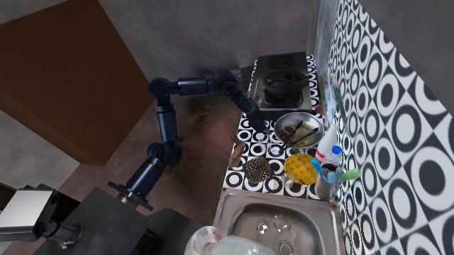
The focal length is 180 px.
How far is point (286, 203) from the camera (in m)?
0.795
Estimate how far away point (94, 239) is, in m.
0.555
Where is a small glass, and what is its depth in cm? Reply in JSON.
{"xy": [262, 227], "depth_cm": 80.8}
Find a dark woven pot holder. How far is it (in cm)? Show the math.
Location: (264, 171)
Opposite edges: (245, 175), (269, 164)
Apparent span = sqrt((269 - 245)**2 + (175 - 164)**2) = 26 px
True span ~ 14.0 cm
Distance from the camera = focal length * true span / apparent span = 180 * 14.0 / 26 = 96.9 cm
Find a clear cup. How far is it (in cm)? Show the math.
Location: (266, 139)
Opposite edges: (264, 134), (264, 152)
Apparent span = 152 - 134 = 18 px
True span ~ 10.0 cm
Distance from the camera = focal length * true span / apparent span = 180 * 10.0 / 18 = 100.0 cm
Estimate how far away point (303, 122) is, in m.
1.007
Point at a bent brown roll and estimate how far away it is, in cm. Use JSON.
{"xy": [234, 156], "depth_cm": 96.5}
